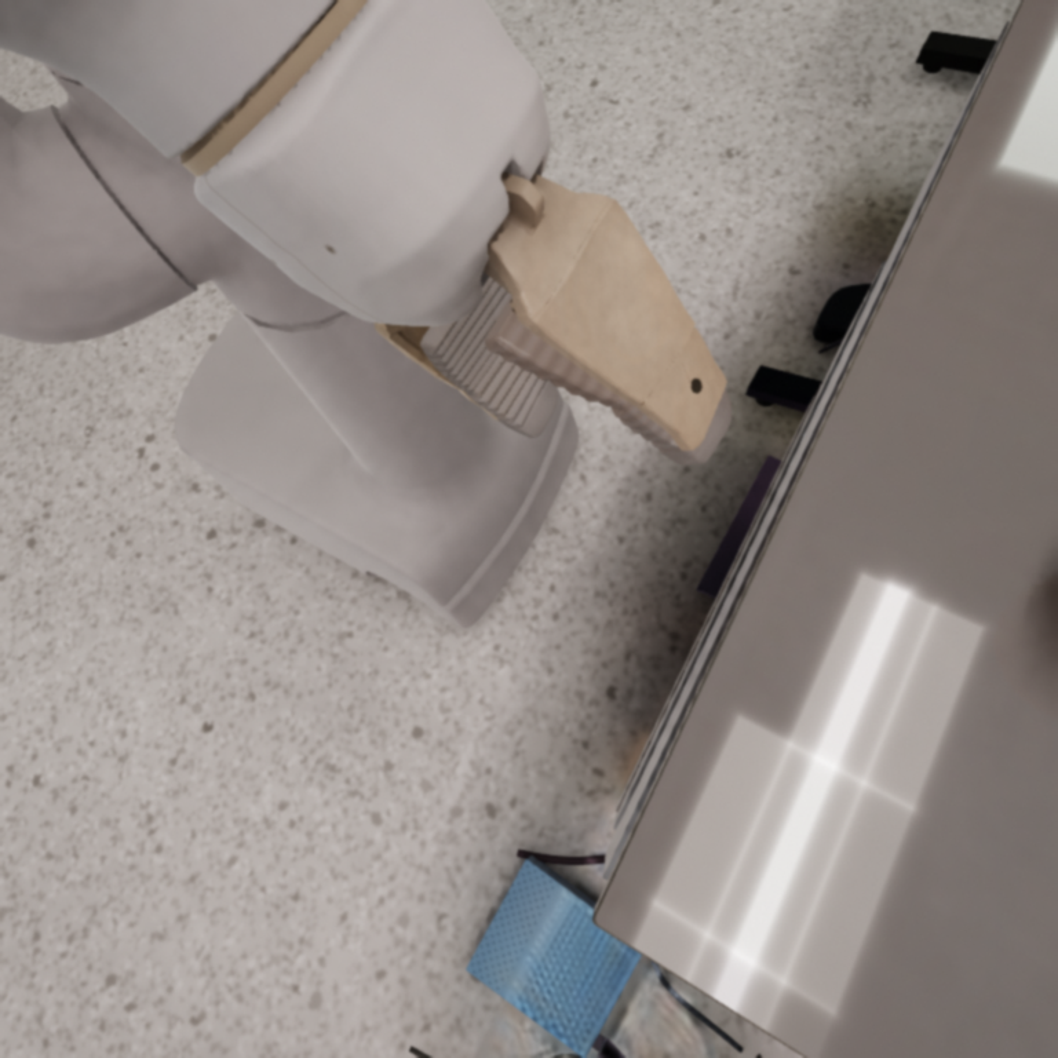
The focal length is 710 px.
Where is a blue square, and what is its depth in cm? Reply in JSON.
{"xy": [555, 953], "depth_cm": 92.3}
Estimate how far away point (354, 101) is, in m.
0.153
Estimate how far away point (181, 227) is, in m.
0.450
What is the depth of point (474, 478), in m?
0.921
